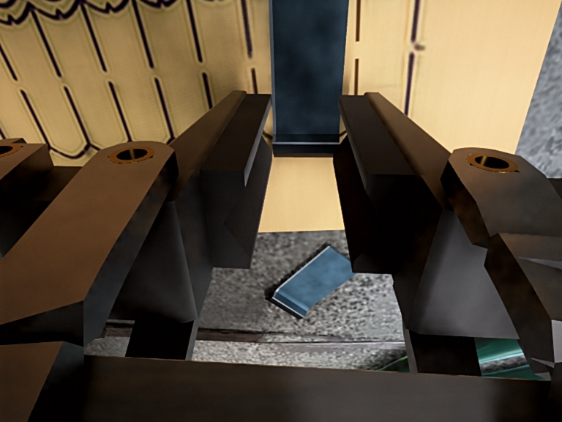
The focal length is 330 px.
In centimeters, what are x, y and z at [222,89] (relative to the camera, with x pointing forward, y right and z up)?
(11.4, -2.0, 4.2)

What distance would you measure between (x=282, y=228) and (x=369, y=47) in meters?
0.076

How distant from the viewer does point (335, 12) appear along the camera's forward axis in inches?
3.88

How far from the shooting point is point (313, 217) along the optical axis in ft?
0.458

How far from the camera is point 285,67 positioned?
4.24 inches

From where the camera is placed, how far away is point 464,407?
0.073ft

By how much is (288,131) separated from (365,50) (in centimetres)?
3.6

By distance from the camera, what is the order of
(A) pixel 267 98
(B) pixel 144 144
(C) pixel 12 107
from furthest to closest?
(C) pixel 12 107
(A) pixel 267 98
(B) pixel 144 144

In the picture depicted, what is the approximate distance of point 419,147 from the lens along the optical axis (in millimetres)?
60

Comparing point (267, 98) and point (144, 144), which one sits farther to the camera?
point (267, 98)

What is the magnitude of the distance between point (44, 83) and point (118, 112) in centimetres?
2.6

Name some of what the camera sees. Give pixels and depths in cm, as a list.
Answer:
- thin file [391,344]: 20.7 cm

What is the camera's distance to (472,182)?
3.9 cm

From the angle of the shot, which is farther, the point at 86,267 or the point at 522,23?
the point at 522,23

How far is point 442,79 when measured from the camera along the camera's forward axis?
10.7 centimetres

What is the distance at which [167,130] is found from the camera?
123 millimetres

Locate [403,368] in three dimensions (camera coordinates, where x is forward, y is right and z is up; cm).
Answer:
(20.2, 7.5, -9.7)

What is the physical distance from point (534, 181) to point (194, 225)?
4.6 cm
